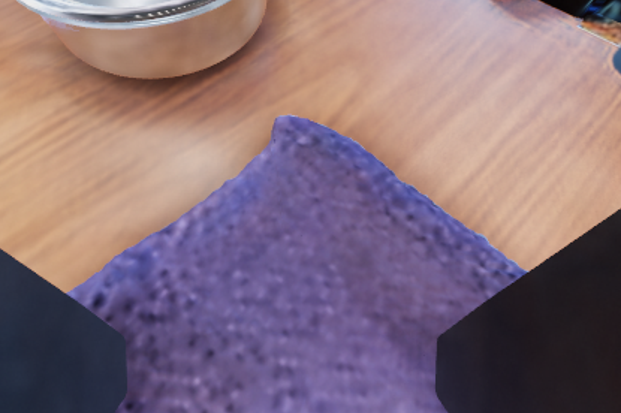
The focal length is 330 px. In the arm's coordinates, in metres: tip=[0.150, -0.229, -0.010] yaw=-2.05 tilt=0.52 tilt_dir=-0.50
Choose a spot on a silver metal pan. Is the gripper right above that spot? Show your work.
Silver metal pan: pixel (219, 29)
Going straight down, the gripper lands at: (280, 361)
Offset right in the picture ≈ -0.022 m
Offset up in the picture ≈ 0.105 m
Picture right, in the arm's axes = (cos(yaw), sin(yaw)) = (cos(-2.05), sin(-2.05)) = (-0.461, -0.887)
Picture up, in the arm's axes = (-sin(yaw), cos(yaw)) = (0.887, -0.461)
Move = offset right · picture right + offset up · picture up = -0.022 · (-0.461, -0.887) + 0.105 · (0.887, -0.461) = (0.103, -0.029) m
Goal = tip + move = (0.150, -0.229) + (0.103, -0.029) = (0.253, -0.258) m
Distance to move = √(0.103² + (-0.029)²) = 0.107 m
Lined up (within 0.02 m)? 0.107 ≥ 0.02, so no
